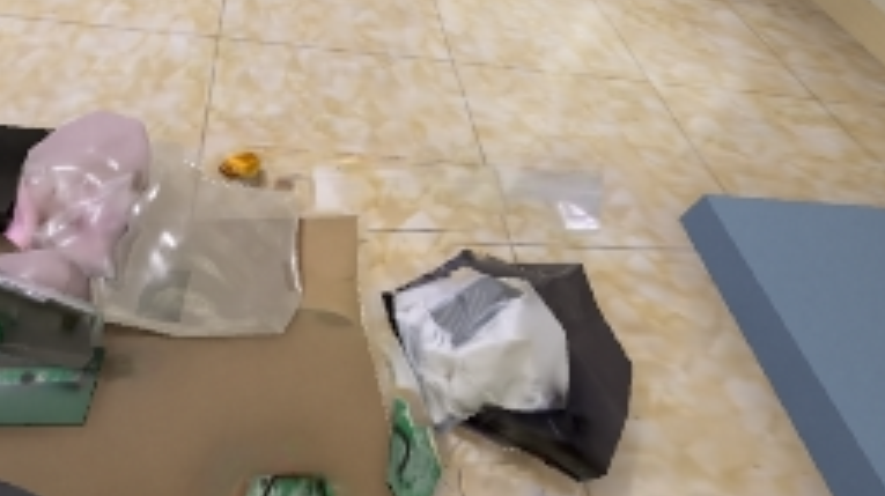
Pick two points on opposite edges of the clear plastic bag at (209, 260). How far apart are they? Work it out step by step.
Actual size ≈ 24.1 cm
Opposite edges: (128, 226), (301, 300)
Size in the image = √((301 − 128)² + (300 − 226)²) = 188 px
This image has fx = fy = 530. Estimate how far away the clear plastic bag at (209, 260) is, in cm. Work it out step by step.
Distance from the camera = focal length × actual size / size in the image = 530 × 24.1 / 188 = 67.9 cm
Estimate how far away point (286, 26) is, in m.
1.104
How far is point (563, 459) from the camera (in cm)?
59.9
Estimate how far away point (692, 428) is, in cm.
69.2
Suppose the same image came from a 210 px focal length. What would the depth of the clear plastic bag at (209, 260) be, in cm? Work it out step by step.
Distance from the camera = focal length × actual size / size in the image = 210 × 24.1 / 188 = 26.9 cm
